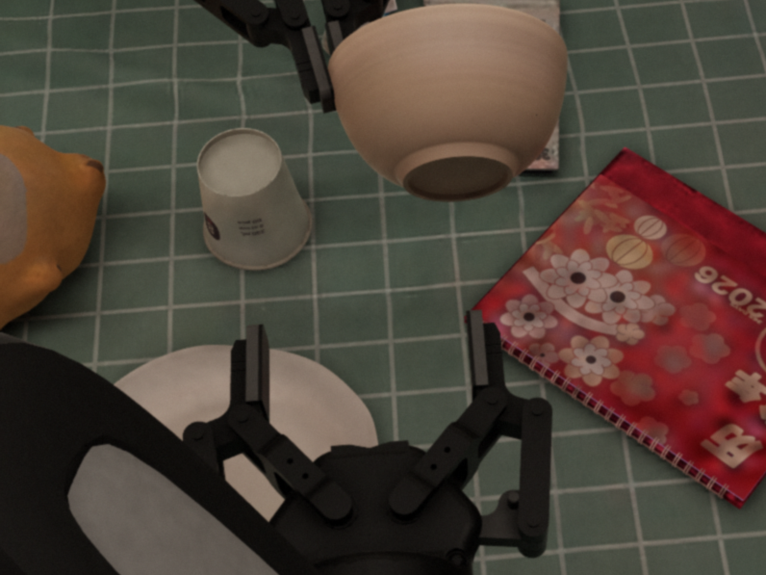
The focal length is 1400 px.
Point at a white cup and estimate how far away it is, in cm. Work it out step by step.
Position in the image: (245, 223)
Edge pixels: (248, 128), (261, 270)
Size in the image = √((261 - 248)² + (270 - 128)²) = 143 px
Physical size ≈ 9.6 cm
Depth = focal length × physical size / size in the image = 1400 × 9.6 / 143 = 94.0 cm
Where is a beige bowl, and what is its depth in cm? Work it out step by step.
Position in the image: (421, 132)
Edge pixels: (342, 124), (566, 79)
Size in the image = √((566 - 342)² + (124 - 79)²) = 228 px
Physical size ≈ 10.8 cm
Depth = focal length × physical size / size in the image = 1400 × 10.8 / 228 = 66.3 cm
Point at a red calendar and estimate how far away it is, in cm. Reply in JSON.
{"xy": [714, 310], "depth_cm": 91.3}
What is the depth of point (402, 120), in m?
0.637
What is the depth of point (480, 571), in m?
0.839
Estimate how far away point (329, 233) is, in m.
0.962
